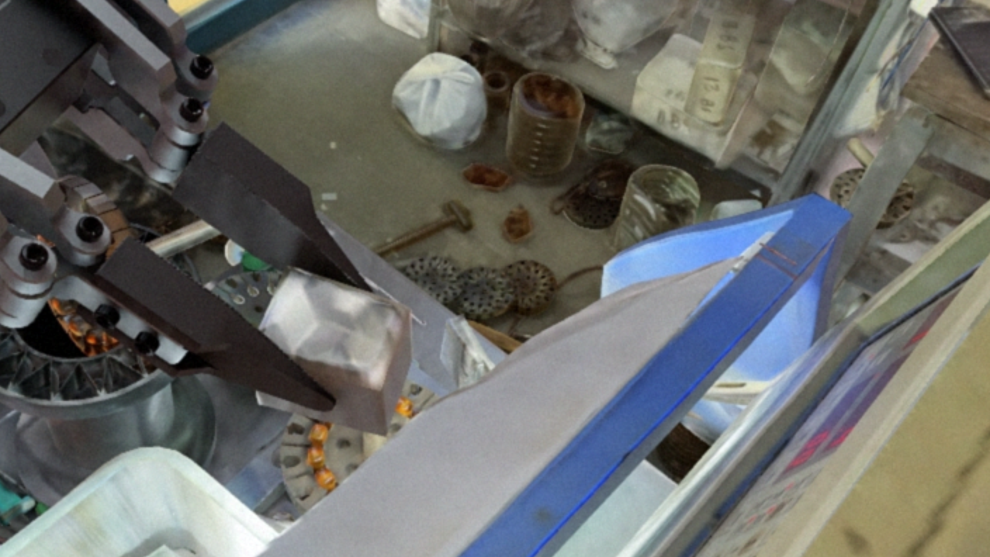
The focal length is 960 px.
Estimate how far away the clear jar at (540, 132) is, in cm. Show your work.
Physical size ~ 20.2 cm
Edge pixels: (531, 174), (553, 76)
Apparent size = sqrt((553 - 531)**2 + (174 - 76)**2) = 100 px
Distance = focal length * physical size / apparent size = 960 * 20.2 / 100 = 193.9 cm
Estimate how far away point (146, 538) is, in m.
0.488
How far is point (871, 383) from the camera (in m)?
0.406
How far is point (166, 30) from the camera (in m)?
0.219
